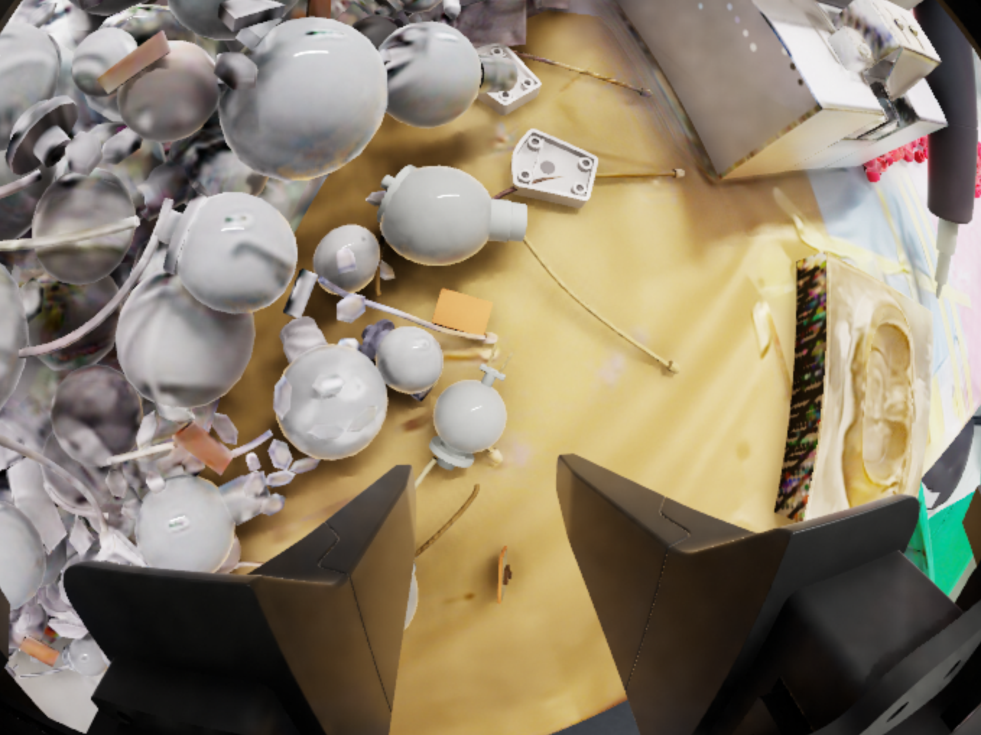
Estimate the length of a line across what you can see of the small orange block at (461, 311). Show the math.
Actual size ≈ 1.9 cm
Opposite edges: (436, 305), (488, 319)
Apparent size = √((488 − 436)² + (319 − 305)²) = 54 px
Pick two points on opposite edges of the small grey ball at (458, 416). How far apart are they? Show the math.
Actual size ≈ 2.3 cm
Opposite edges: (433, 410), (504, 428)
Apparent size = √((504 − 433)² + (428 − 410)²) = 73 px
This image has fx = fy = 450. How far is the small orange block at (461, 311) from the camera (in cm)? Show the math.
Distance from the camera = focal length × actual size / apparent size = 450 × 1.9 / 54 = 15.8 cm
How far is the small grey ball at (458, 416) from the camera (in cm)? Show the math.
Distance from the camera = focal length × actual size / apparent size = 450 × 2.3 / 73 = 14.2 cm
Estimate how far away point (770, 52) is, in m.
0.093
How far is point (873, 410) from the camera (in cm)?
15.3
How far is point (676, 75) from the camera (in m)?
0.147
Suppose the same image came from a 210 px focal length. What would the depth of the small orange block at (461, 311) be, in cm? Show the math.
Distance from the camera = focal length × actual size / apparent size = 210 × 1.9 / 54 = 7.4 cm
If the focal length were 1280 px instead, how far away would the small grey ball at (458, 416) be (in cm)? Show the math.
Distance from the camera = focal length × actual size / apparent size = 1280 × 2.3 / 73 = 40.3 cm
